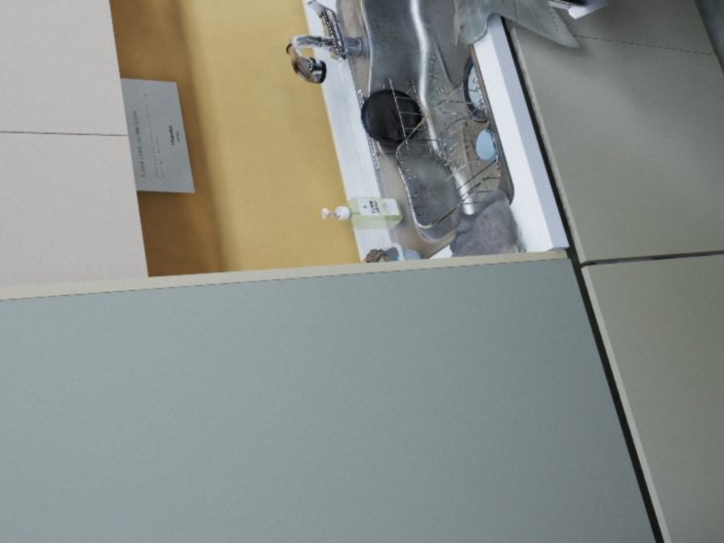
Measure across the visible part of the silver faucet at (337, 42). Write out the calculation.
Physical span ≈ 11.5 cm
Edge pixels: (322, 30), (356, 57)
Apparent span = √((356 - 322)² + (57 - 30)²) = 43 px
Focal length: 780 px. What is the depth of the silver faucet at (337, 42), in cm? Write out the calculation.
Distance = focal length × physical span / apparent span = 780 × 11.5 / 43 = 208.6 cm
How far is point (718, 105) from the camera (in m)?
2.000
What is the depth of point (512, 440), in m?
1.315
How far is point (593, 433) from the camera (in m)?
1.408
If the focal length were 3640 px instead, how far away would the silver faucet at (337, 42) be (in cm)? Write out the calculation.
Distance = focal length × physical span / apparent span = 3640 × 11.5 / 43 = 973.5 cm
